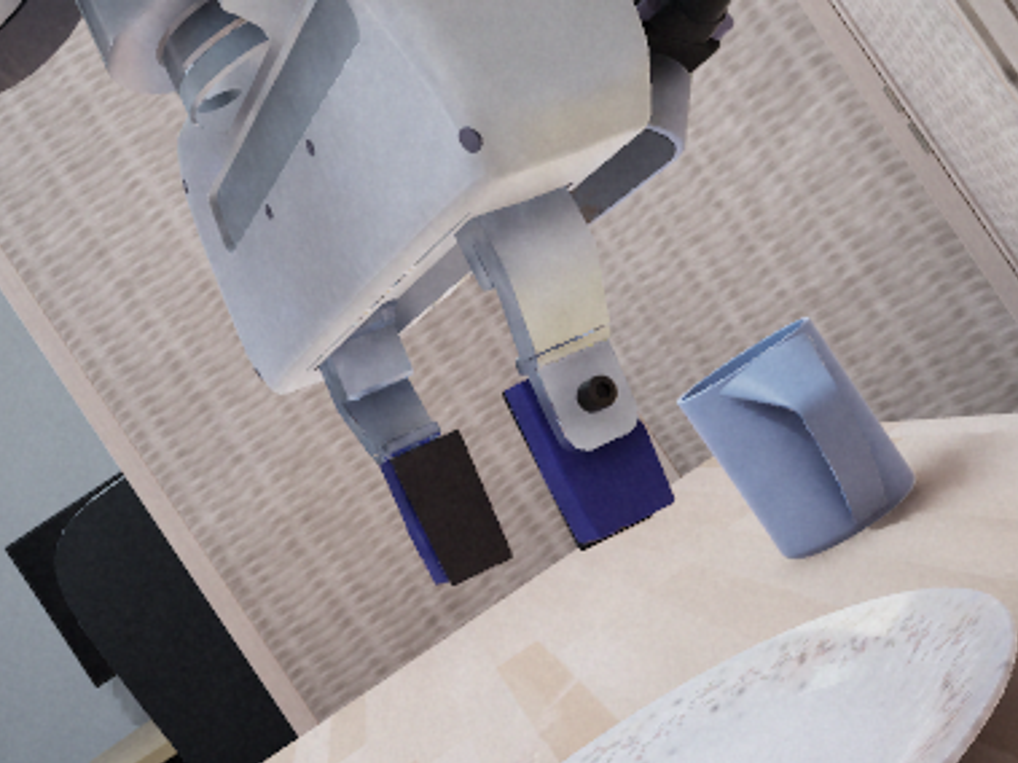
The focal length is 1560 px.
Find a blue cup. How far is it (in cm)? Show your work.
Location: (750, 409)
Edges: (736, 485), (864, 399)
Span in pixels = √((864 − 736)² + (485 − 399)²) = 154 px
Real span ≈ 7.6 cm
Depth = focal length × real span ÷ span in pixels = 1560 × 7.6 ÷ 154 = 77.0 cm
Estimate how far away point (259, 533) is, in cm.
136.7
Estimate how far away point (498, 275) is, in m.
0.292
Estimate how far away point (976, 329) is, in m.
1.134
